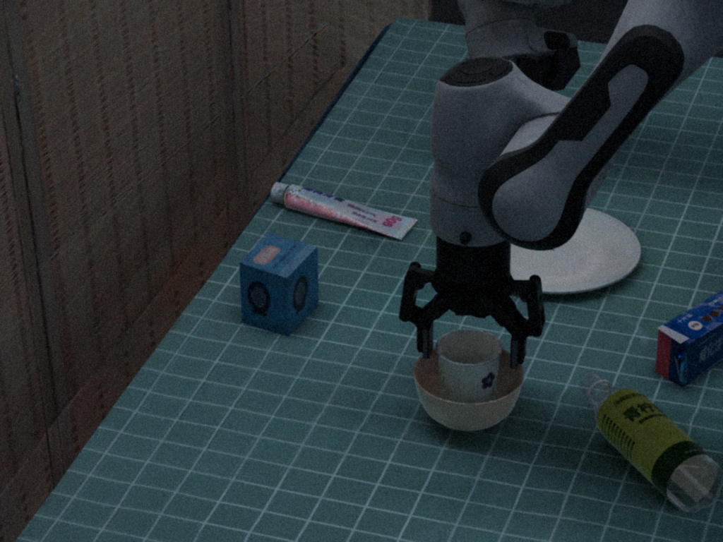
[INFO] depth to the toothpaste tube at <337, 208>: 2.68 m
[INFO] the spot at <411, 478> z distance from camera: 2.25 m
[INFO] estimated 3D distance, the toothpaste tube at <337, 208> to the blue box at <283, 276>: 0.27 m
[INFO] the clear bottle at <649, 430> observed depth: 2.22 m
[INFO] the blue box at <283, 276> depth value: 2.43 m
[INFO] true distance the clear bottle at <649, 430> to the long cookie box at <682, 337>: 0.17 m
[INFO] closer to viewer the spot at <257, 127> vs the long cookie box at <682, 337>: the long cookie box at <682, 337>
